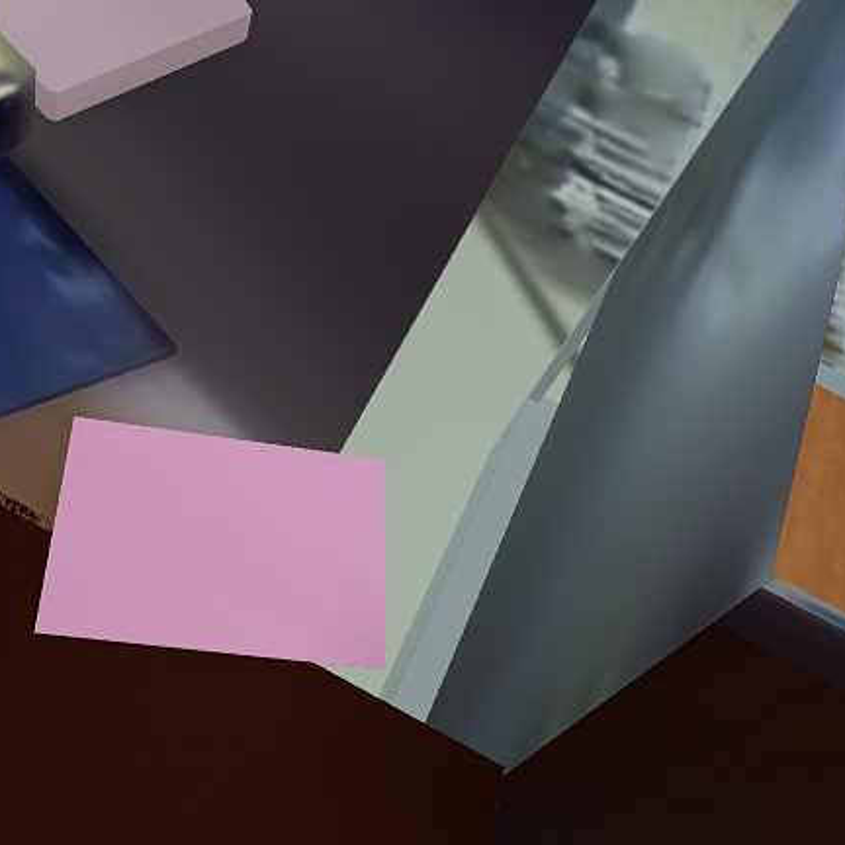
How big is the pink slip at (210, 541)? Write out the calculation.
Actual size ≈ 14.0 cm
Edge pixels: (54, 524), (384, 561)
Size in the image = √((384 − 54)² + (561 − 524)²) = 332 px
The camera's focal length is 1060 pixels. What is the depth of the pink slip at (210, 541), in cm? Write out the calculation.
Distance from the camera = focal length × actual size / size in the image = 1060 × 14.0 / 332 = 44.7 cm
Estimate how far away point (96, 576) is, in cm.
42.7
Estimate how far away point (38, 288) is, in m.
0.492
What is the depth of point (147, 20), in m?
0.589
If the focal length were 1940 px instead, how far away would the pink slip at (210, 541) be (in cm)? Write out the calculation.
Distance from the camera = focal length × actual size / size in the image = 1940 × 14.0 / 332 = 81.8 cm
